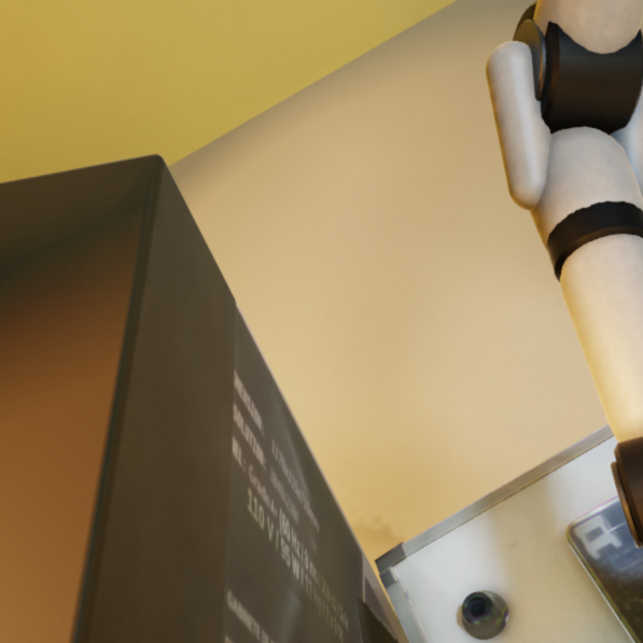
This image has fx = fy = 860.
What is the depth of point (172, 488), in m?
0.413
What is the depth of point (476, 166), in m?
2.157
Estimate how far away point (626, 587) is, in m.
0.650
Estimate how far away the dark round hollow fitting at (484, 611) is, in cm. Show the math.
Actual span ≈ 3.8 cm
Opposite edges: (484, 590), (484, 639)
Span in pixels = 639 - 590 = 49 px
Distance from the camera = focal length * actual span / span in pixels = 860 * 3.8 / 49 = 66.7 cm
